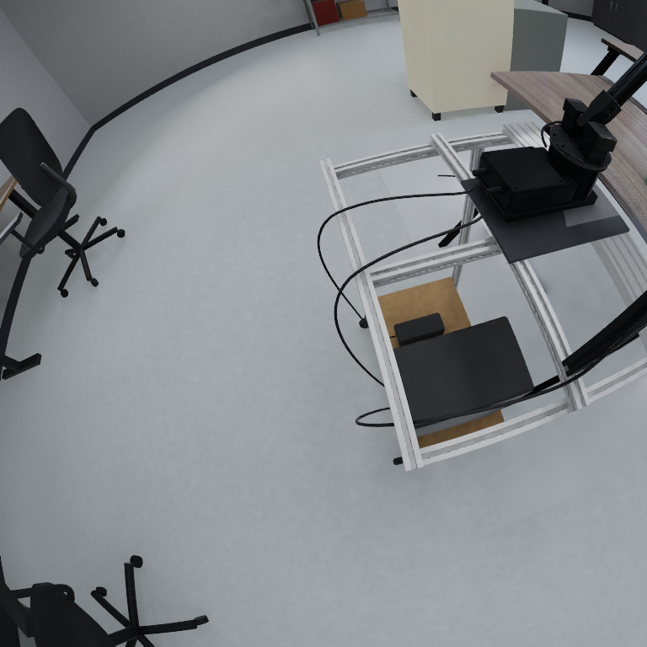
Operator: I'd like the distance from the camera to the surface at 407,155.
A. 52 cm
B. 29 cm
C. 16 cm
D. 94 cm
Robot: A. 52 cm
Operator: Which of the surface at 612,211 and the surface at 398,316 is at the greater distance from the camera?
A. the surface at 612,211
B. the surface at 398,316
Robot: B. the surface at 398,316
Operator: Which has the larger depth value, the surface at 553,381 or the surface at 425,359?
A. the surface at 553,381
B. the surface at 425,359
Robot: A. the surface at 553,381
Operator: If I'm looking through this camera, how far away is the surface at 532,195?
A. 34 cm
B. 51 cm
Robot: A. 34 cm
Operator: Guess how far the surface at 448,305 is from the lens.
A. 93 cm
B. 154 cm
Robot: A. 93 cm
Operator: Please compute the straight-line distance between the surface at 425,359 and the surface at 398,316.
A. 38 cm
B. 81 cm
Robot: A. 38 cm
